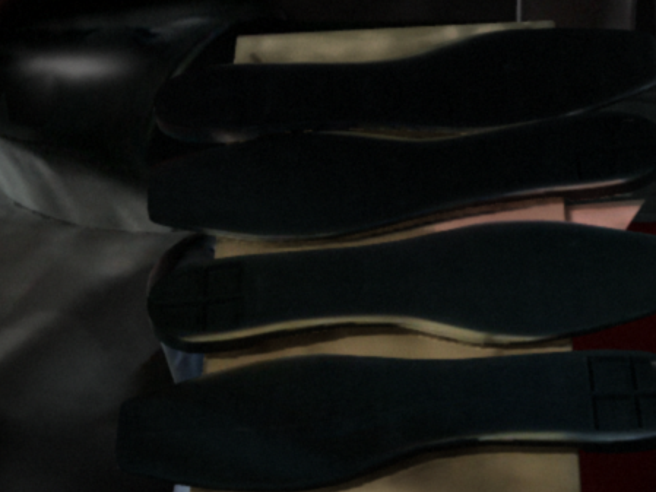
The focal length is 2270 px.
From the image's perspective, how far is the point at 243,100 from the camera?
112.1 cm

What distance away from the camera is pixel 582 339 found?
1.171 metres

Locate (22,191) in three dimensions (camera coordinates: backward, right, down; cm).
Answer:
(-149.0, -20.0, -3.6)

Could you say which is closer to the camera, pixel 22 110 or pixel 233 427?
pixel 233 427

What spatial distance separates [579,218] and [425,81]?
0.120m

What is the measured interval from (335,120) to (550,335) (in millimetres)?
181

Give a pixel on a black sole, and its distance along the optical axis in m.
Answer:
(227, 429), 0.964 m

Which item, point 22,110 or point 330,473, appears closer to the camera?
point 330,473

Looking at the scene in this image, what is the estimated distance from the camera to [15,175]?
1478 mm

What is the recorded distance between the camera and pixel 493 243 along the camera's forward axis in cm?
103.2

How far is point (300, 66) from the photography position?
1136 mm

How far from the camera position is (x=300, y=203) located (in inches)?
42.01

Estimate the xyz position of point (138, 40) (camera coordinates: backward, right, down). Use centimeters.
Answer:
(-142.8, -12.0, -13.0)

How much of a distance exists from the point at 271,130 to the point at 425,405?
0.665ft

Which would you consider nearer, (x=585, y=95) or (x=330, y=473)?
(x=330, y=473)

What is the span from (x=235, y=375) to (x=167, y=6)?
50.1cm

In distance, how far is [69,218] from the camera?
1.491 meters

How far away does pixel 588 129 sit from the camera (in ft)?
3.547
